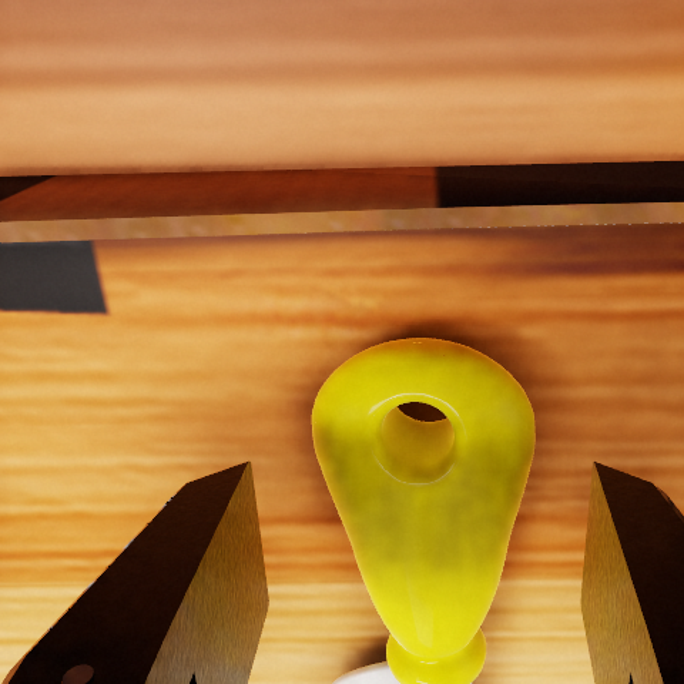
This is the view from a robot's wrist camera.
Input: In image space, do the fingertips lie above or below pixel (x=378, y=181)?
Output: Below.
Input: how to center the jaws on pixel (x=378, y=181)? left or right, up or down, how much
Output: Left: 0.5 cm and up: 4.8 cm.
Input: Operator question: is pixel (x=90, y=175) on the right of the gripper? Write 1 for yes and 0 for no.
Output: 0
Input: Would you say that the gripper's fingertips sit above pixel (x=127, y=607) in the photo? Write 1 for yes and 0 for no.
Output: 1.
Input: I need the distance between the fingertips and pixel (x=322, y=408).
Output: Approx. 2.3 cm.
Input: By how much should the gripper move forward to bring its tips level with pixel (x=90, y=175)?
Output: Approx. 1.6 cm.
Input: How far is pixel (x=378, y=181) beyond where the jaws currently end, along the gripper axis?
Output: Approx. 0.9 cm.
